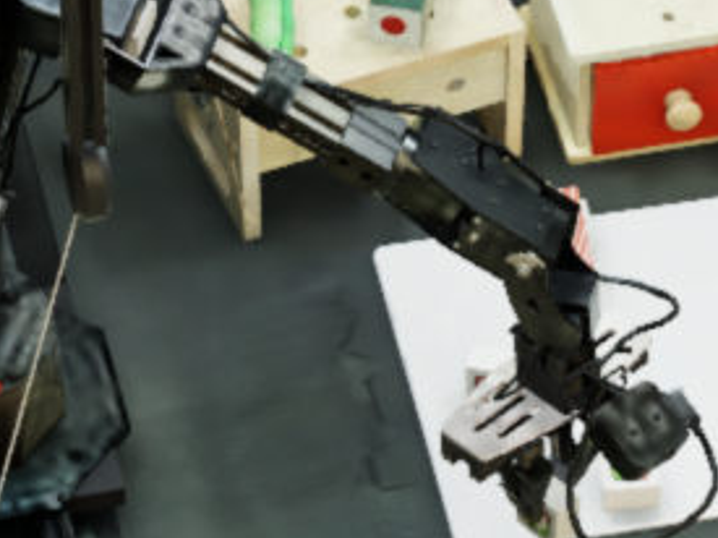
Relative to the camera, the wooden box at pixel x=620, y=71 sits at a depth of 456cm.
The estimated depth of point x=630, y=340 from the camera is 427cm.
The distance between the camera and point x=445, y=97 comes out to 456cm.
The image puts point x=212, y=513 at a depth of 441cm.
